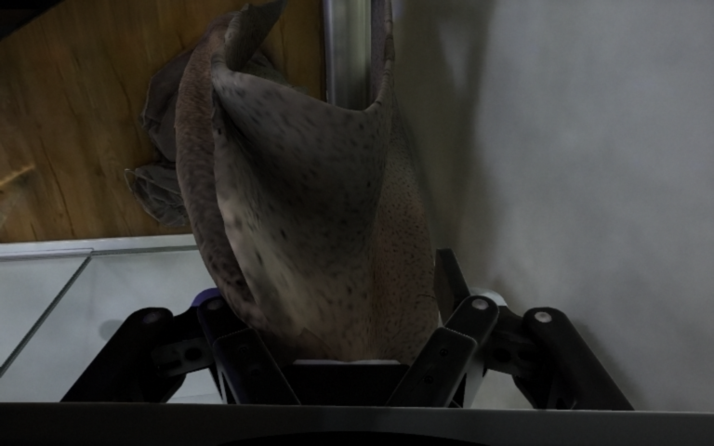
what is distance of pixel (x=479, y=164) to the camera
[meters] 0.23 m
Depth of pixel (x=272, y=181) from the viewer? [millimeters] 133 mm
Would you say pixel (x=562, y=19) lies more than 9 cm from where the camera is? Yes
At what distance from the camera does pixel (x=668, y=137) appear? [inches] 4 in
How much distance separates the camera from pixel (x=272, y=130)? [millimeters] 130 mm
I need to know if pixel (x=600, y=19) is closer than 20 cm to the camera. Yes
